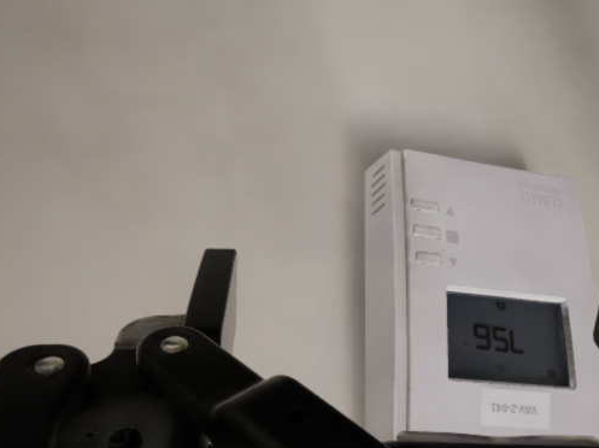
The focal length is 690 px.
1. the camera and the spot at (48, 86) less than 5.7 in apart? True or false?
False
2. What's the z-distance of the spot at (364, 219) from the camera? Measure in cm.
26.7 cm from the camera.
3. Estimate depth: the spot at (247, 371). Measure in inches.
Close to 4.2 in.
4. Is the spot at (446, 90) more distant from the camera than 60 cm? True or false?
False
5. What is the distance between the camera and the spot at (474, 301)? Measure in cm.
Estimated at 24.5 cm.
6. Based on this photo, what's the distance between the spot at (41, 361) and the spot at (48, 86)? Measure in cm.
About 16.7 cm apart.
